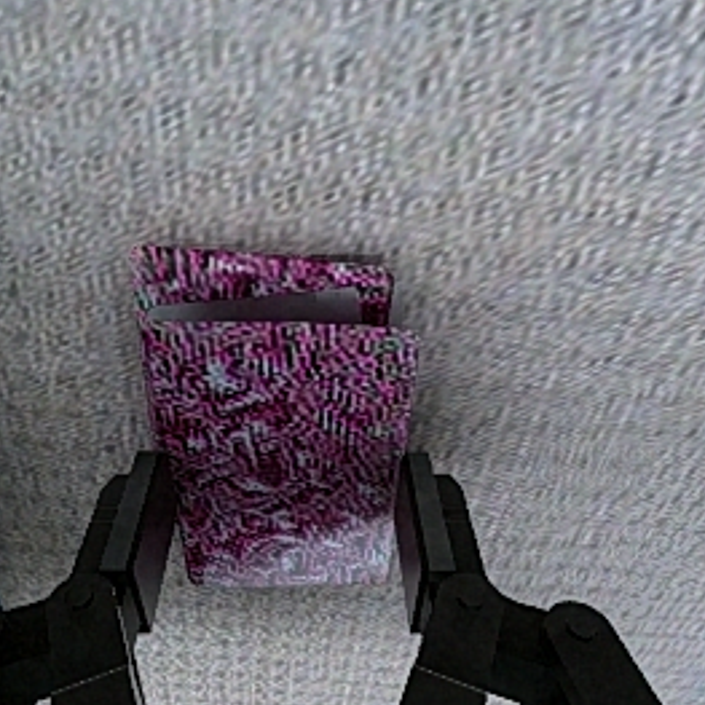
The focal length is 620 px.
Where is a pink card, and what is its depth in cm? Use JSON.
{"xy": [298, 400], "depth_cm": 13.8}
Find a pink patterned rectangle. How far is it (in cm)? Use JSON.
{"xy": [373, 293], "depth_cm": 13.6}
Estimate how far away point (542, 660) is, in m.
0.110
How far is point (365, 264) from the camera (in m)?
0.138
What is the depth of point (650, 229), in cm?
13.3
